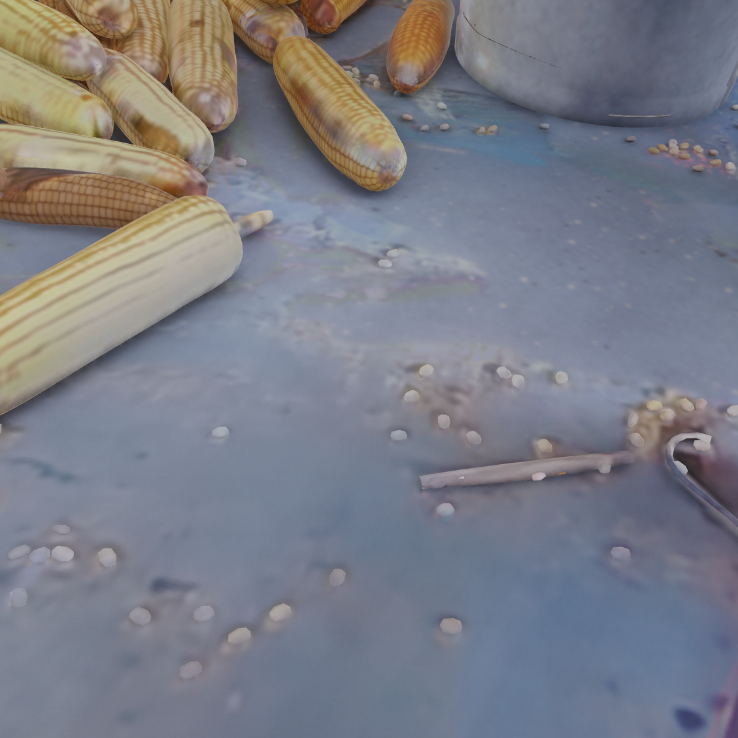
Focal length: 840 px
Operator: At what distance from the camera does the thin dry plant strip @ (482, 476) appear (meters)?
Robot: 0.429 m
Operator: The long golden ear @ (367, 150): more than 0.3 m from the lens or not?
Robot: yep
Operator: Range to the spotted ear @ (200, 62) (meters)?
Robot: 0.641 m
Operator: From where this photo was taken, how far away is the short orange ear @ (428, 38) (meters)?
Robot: 0.719 m
